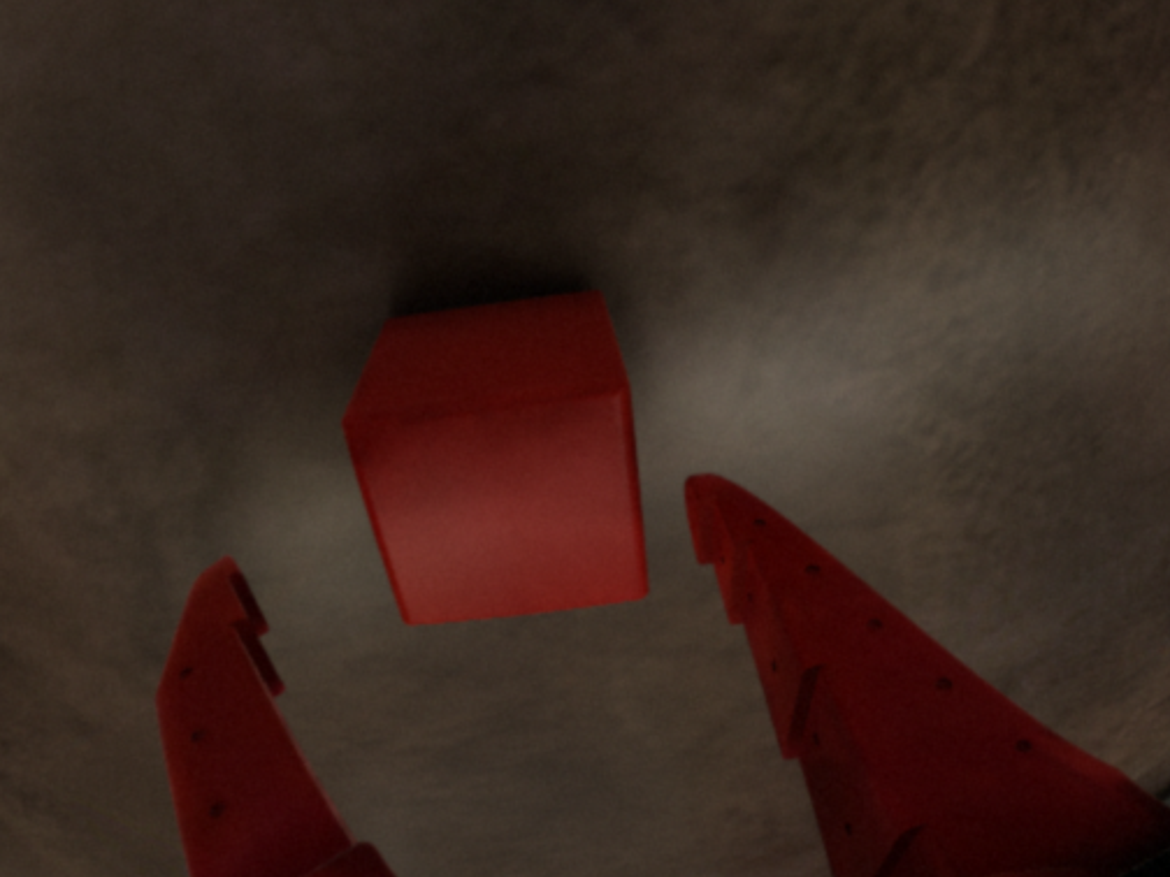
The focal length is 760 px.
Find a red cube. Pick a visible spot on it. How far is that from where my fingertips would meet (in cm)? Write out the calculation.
Where the fingertips would meet: at (558, 500), depth ≈ 10.3 cm
Red cube: at (523, 437), depth ≈ 9.5 cm
Forward = object depth − fingertip depth = 9.5 − 10.3 = -0.8 cm
Right of the fingertips ≈ -0.4 cm
Down from the fingertips ≈ -1.0 cm
Distance = √(forward² + right² + down²) = √((-0.8)² + (-0.4)² + (-1.0)²) = 1.3 cm
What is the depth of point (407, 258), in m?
0.125
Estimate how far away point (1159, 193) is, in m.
0.128
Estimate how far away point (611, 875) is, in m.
0.205
